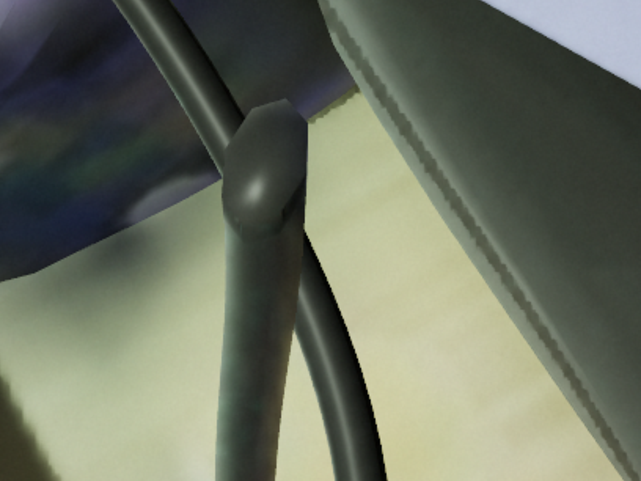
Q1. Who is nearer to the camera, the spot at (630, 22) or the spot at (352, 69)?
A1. The spot at (630, 22)

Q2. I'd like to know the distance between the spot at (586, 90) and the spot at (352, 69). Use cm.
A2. 10.7 cm

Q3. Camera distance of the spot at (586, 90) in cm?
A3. 18.7 cm

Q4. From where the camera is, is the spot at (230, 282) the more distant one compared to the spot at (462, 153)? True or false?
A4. False

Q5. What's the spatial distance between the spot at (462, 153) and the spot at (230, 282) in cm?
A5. 11.9 cm

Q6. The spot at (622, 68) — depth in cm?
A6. 12.3 cm

